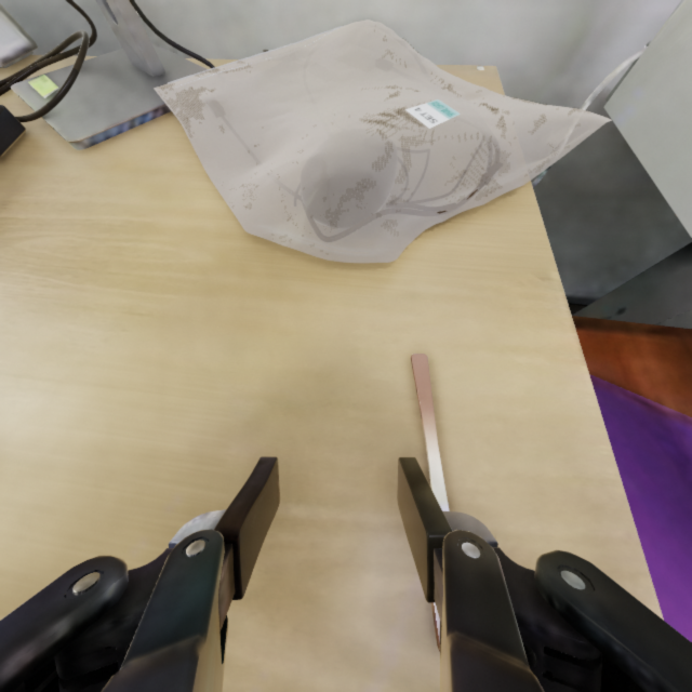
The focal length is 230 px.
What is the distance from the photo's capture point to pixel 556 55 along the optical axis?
38.3 cm

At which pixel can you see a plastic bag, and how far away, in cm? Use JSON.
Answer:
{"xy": [380, 172], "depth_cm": 19.4}

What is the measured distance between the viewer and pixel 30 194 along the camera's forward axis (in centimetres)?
25.5

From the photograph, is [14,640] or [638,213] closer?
[14,640]

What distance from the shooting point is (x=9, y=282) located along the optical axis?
0.204 metres

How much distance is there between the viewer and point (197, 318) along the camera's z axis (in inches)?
7.29

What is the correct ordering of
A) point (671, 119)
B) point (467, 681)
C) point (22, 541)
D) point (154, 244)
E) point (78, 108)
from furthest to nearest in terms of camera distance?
point (78, 108)
point (671, 119)
point (154, 244)
point (22, 541)
point (467, 681)

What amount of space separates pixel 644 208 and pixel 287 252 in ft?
2.933

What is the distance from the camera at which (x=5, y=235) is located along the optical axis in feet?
0.752

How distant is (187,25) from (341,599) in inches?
31.41

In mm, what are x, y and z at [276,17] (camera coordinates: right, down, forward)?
(-116, -546, 388)

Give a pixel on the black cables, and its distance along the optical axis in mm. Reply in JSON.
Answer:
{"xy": [55, 51], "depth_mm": 361}

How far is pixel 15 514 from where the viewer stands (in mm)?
134

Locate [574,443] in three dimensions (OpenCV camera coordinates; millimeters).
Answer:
(140, 60, 143)

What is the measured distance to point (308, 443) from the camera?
146 mm

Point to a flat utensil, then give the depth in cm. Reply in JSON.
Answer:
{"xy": [426, 404], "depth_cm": 15.1}

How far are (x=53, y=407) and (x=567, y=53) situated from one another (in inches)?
31.23

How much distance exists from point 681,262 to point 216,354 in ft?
3.338

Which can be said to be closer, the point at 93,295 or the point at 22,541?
the point at 22,541

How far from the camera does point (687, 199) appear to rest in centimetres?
25.6
